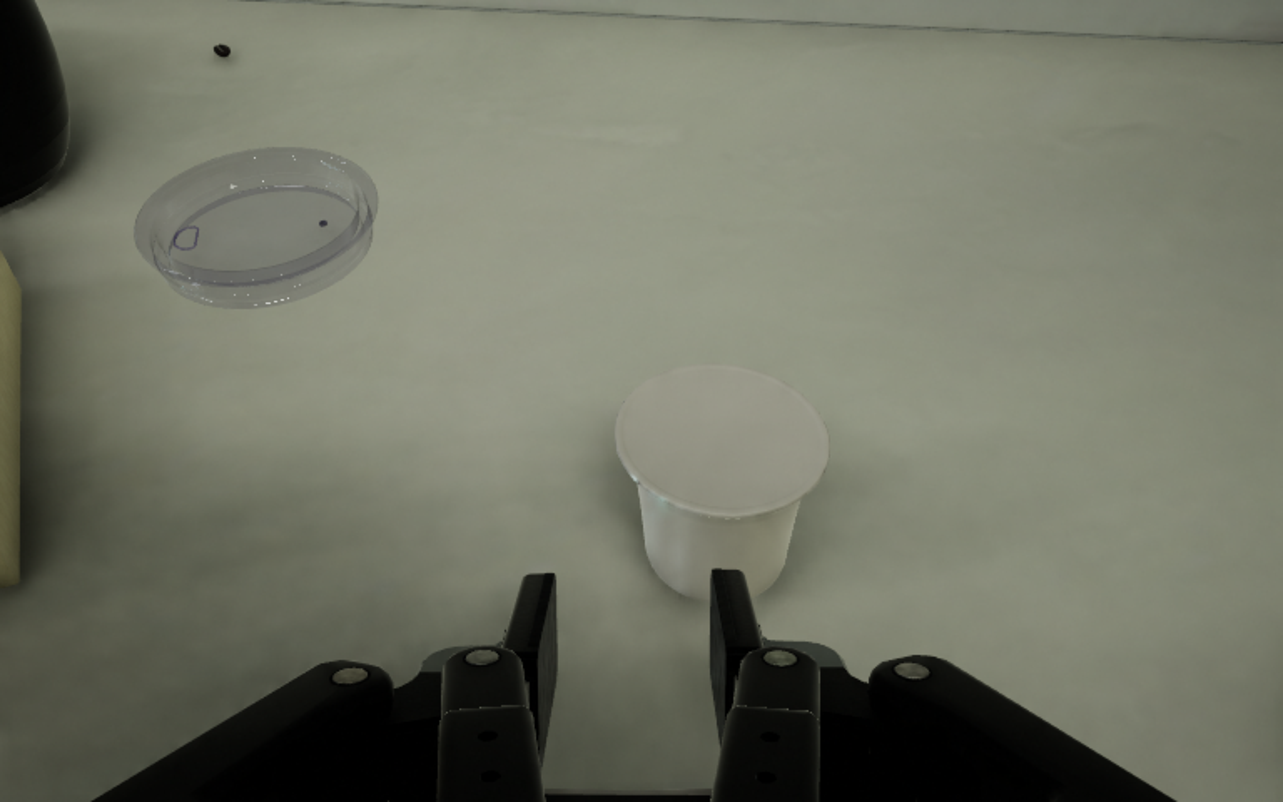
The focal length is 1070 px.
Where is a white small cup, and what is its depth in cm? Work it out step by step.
Pixel: (715, 433)
Endpoints: (661, 578), (753, 369)
Apparent span = sqrt((753 - 661)**2 + (578 - 369)**2) = 228 px
Actual span ~ 5.8 cm
Distance = focal length * actual span / apparent span = 1070 * 5.8 / 228 = 27.2 cm
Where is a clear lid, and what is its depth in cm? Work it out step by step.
Pixel: (258, 211)
Endpoints: (133, 228), (372, 228)
Apparent span = 372 - 133 = 239 px
Actual span ~ 8.0 cm
Distance = focal length * actual span / apparent span = 1070 * 8.0 / 239 = 35.8 cm
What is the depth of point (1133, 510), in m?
0.293
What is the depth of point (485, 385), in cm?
32.9
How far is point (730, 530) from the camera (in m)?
0.243
